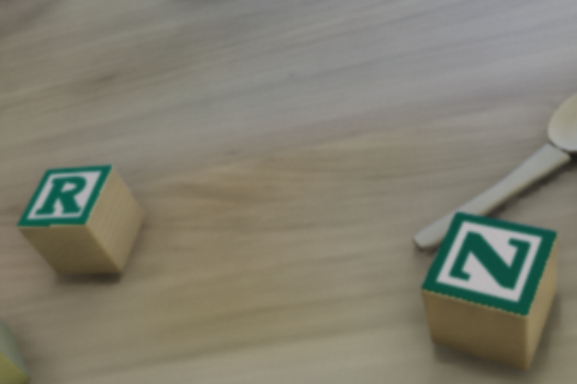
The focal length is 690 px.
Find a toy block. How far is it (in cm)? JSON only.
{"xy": [500, 288], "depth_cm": 17.6}
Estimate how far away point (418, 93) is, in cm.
27.7
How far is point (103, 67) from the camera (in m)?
0.35
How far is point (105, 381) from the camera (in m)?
0.23
